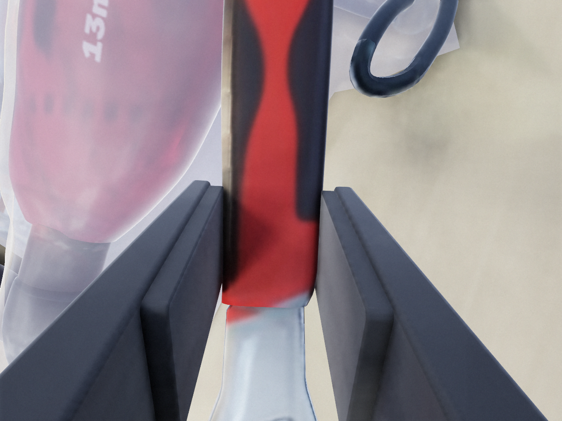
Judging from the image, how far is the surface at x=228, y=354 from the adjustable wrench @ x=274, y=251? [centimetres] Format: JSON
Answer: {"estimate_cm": 2.5}
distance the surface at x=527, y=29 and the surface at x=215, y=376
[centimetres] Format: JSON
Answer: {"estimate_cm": 22.5}
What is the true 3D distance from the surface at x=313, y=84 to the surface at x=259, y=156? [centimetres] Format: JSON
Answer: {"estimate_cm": 2.0}
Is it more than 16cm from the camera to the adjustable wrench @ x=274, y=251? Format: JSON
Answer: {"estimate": false}
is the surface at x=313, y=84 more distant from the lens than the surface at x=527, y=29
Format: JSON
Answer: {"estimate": false}
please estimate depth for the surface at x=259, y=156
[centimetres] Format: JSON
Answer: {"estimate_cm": 6.9}
